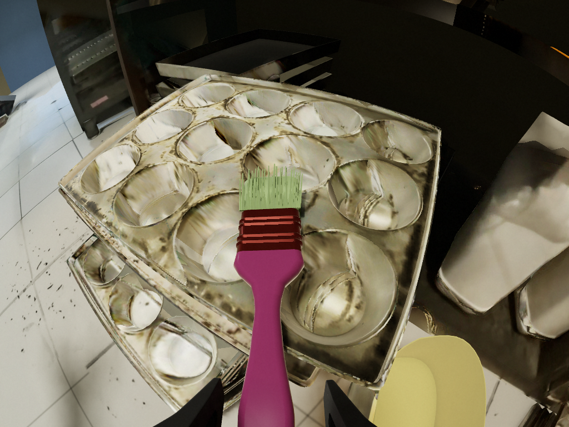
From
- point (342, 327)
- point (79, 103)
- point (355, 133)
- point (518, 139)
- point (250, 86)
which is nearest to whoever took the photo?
point (342, 327)

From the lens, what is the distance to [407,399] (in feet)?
0.828

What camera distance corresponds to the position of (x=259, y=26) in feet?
2.507

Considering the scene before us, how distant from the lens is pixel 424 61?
51.6 cm

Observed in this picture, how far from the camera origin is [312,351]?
122 millimetres

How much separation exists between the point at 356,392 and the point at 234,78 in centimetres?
45.0

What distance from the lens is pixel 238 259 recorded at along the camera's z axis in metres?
0.142

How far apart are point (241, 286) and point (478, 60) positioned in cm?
66.8

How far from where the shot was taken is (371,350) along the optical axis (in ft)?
0.393

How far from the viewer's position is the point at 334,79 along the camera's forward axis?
73.1 centimetres

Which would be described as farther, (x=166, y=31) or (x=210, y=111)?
(x=166, y=31)

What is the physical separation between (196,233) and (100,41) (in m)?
0.921

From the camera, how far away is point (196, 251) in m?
0.189

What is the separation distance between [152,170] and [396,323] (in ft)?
0.765

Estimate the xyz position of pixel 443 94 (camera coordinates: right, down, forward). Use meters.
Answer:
(0.400, -0.299, 0.537)

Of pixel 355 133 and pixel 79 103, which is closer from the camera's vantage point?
pixel 355 133

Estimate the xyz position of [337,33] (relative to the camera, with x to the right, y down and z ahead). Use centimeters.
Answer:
(15.0, -50.9, 61.9)
